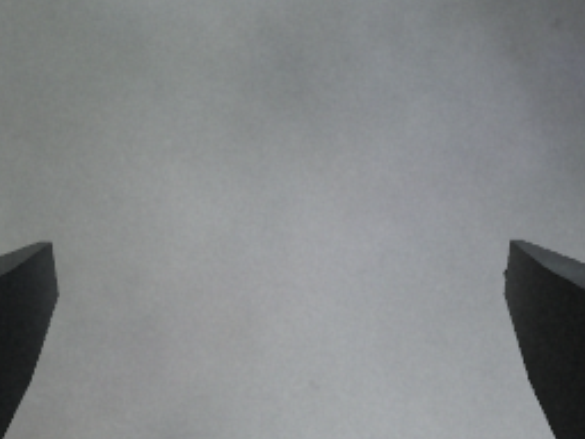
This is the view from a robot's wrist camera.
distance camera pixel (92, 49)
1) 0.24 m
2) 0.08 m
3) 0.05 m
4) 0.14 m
1) 0.24 m
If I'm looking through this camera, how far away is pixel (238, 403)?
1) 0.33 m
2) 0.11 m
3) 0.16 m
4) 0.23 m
4) 0.23 m
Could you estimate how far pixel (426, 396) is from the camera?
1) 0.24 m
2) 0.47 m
1) 0.24 m
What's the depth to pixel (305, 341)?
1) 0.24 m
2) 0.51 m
1) 0.24 m
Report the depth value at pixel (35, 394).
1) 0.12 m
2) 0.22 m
2) 0.22 m
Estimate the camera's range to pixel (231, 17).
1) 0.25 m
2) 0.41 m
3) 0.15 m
1) 0.25 m
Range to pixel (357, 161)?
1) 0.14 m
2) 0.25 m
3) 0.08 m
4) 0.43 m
2) 0.25 m
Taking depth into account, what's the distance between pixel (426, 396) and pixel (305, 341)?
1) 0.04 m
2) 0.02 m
1) 0.04 m
